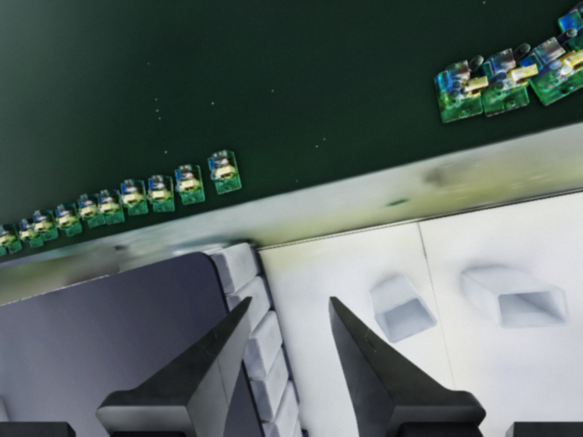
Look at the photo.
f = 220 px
Straight-line distance, pixel column 154, row 397 to the green circuit board @ column 567, row 79: 0.323 metres.
In this image, the depth of the green circuit board @ column 567, row 79 is roughly 0.175 metres.
The Euclidean distance from pixel column 471, row 225 to pixel column 282, row 233 measures 0.165 metres.
From the lens, pixel column 154, row 397 is about 0.069 metres away.
Pixel column 282, row 233 appears at a camera distance of 0.230 metres.
